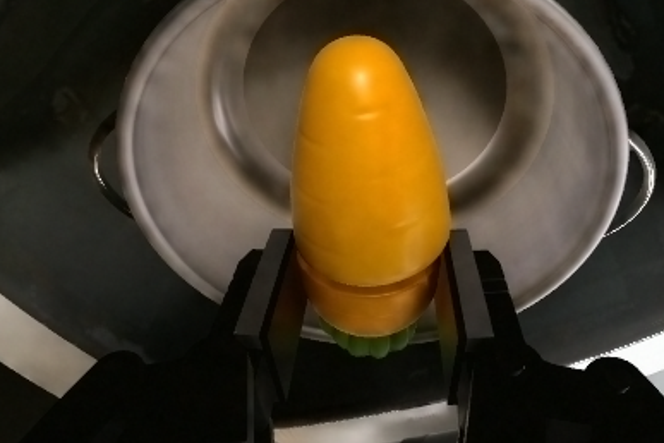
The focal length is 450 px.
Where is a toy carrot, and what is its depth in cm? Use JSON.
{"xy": [371, 110], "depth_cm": 7.5}
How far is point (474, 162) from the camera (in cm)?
15.7
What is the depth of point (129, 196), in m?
0.097
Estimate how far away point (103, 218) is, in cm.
14.7
